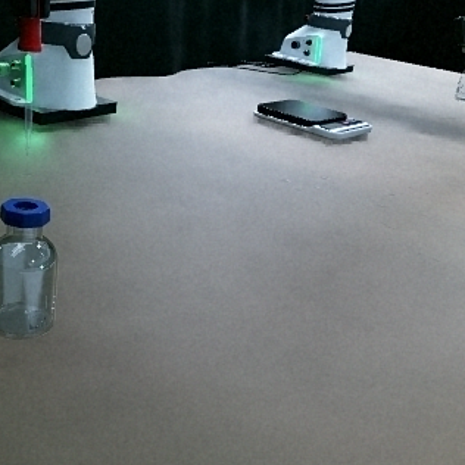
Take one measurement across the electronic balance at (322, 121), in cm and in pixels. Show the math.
Real span ≈ 21.2 cm
Edges: (257, 104), (363, 133)
Apparent span = √((363 - 257)² + (133 - 104)²) = 110 px
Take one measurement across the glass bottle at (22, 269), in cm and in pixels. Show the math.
Real span ≈ 11.0 cm
Edges: (22, 199), (22, 339)
Apparent span = 339 - 199 = 140 px
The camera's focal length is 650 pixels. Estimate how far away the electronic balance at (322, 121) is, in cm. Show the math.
Distance from the camera = focal length · real span / apparent span = 650 · 21.2 / 110 = 125.3 cm
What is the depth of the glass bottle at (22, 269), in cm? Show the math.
Distance from the camera = focal length · real span / apparent span = 650 · 11.0 / 140 = 51.1 cm
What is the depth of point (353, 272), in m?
0.70
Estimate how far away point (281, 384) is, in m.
0.50
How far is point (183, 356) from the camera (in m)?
0.52
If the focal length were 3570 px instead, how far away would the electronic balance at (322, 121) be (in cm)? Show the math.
Distance from the camera = focal length · real span / apparent span = 3570 · 21.2 / 110 = 688.0 cm
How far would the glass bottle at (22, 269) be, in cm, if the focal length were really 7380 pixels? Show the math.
Distance from the camera = focal length · real span / apparent span = 7380 · 11.0 / 140 = 579.9 cm
